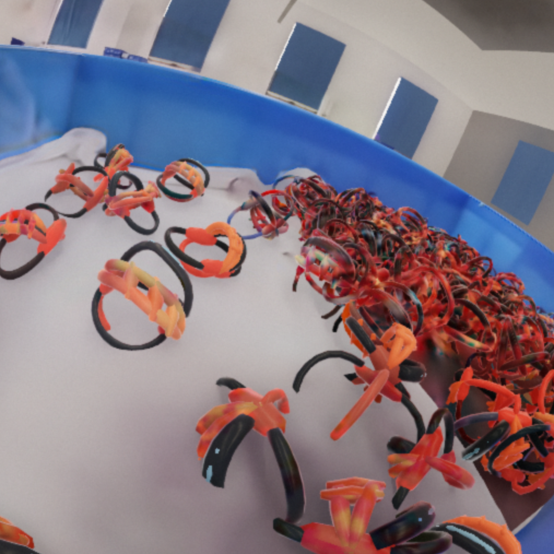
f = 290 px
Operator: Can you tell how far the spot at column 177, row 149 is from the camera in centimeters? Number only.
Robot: 27.3
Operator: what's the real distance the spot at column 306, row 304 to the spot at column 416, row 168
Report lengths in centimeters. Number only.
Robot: 28.7
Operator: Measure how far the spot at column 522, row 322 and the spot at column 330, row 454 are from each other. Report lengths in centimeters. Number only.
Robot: 15.3
